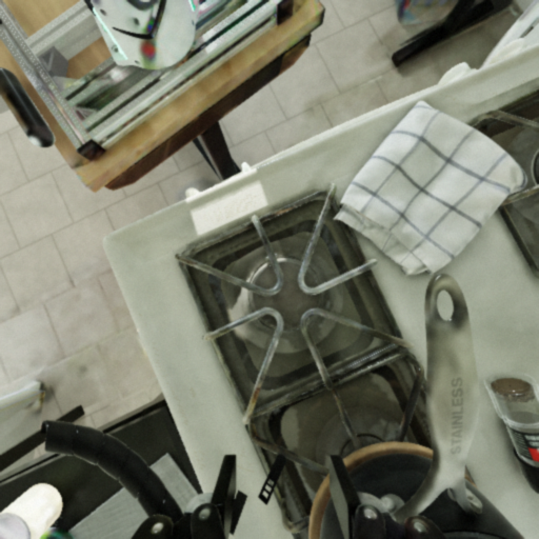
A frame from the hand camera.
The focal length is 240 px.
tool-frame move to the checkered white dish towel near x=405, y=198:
14.9 centimeters right, 21.7 centimeters up, 10.5 centimeters forward
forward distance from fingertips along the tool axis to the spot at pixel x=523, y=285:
12.5 centimeters
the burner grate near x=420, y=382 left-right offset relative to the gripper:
15.0 centimeters right
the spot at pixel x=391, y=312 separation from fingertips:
20.8 centimeters
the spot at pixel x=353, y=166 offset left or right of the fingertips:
9.7 centimeters right
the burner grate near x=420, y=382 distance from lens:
25.3 centimeters
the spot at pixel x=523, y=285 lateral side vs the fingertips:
right
